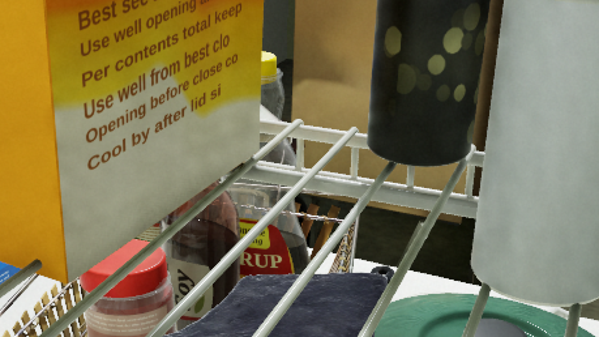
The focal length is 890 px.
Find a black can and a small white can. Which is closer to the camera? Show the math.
Black can: pixel (413, 51), depth ≈ 31.3 cm
Small white can: pixel (565, 59), depth ≈ 21.9 cm
Compare the depths: 21.9 < 31.3
Closer to the camera: small white can
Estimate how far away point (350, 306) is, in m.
0.646
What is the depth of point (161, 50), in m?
0.274
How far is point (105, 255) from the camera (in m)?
0.275
